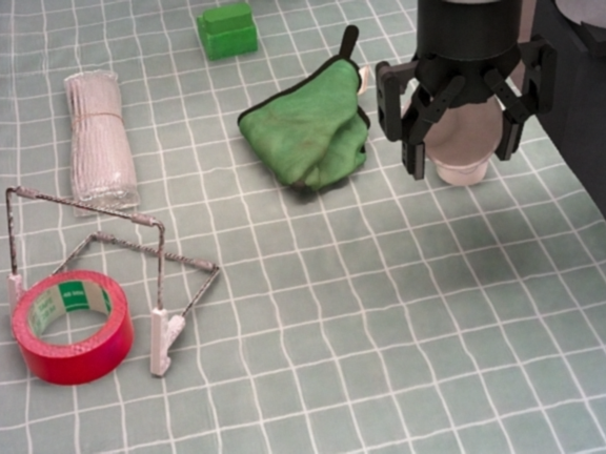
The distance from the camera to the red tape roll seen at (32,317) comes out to 0.857 m.
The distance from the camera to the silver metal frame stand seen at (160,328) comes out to 0.815 m.
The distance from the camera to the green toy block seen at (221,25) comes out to 1.159 m.
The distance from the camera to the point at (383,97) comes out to 0.715 m.
